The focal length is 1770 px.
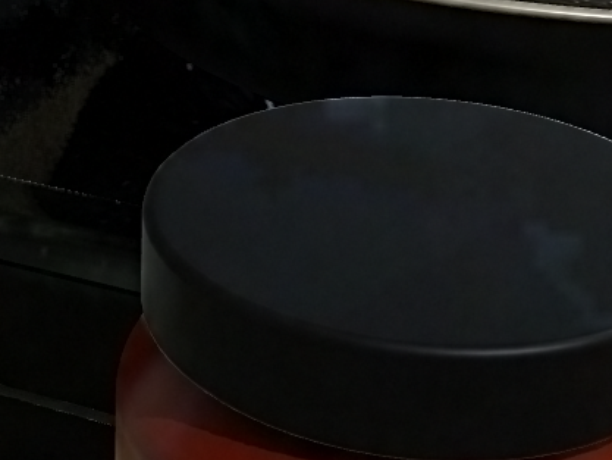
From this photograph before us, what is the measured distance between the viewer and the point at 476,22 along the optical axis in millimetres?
330

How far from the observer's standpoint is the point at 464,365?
18.1cm

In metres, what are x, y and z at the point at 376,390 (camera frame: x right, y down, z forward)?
(0.007, 0.016, 0.183)

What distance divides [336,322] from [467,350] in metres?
0.014

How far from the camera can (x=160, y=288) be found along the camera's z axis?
19.8 cm

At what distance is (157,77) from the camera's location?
0.430m

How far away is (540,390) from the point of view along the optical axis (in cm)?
18.4

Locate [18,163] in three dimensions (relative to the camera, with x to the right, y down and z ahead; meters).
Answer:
(-0.063, -0.014, 0.385)

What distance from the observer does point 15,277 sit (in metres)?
0.344

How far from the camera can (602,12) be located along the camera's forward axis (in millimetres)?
322

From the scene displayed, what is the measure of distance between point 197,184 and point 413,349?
4.2 cm

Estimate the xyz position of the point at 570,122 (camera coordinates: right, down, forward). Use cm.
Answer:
(5.0, -2.1, 34.6)

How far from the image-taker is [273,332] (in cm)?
18.4

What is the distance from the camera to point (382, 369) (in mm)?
181
